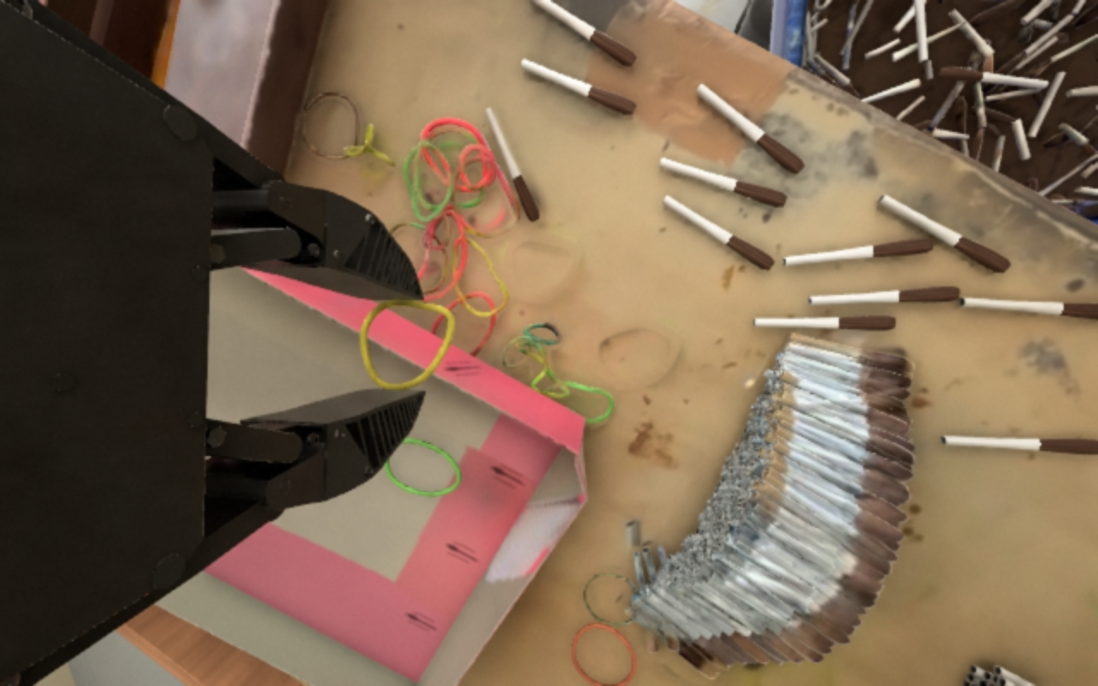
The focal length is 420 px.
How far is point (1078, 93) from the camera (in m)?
0.280
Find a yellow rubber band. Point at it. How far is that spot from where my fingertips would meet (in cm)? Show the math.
Where the fingertips would meet: at (397, 345), depth ~ 18.3 cm
Yellow rubber band: at (431, 307), depth ~ 17.6 cm
Ahead = object depth - fingertip depth = 17.6 - 18.3 = -0.7 cm
Right of the fingertips ~ 1.6 cm
Down from the fingertips ~ -1.6 cm
Total distance = sqrt(ahead**2 + right**2 + down**2) = sqrt((-0.7)**2 + 1.6**2 + (-1.6)**2) = 2.4 cm
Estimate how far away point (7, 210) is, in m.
0.048
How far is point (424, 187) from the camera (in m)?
0.251
